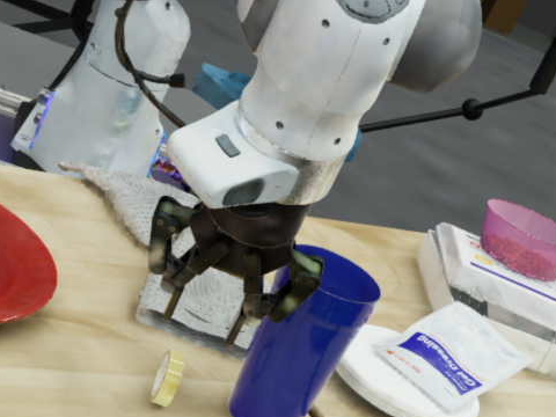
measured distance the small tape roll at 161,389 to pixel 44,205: 0.33 m
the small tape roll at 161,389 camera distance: 1.23 m
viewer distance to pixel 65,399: 1.21 m
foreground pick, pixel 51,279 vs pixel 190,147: pixel 190,147
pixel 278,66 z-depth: 1.03 m
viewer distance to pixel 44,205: 1.50 m
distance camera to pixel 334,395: 1.40 m
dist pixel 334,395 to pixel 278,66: 0.47 m
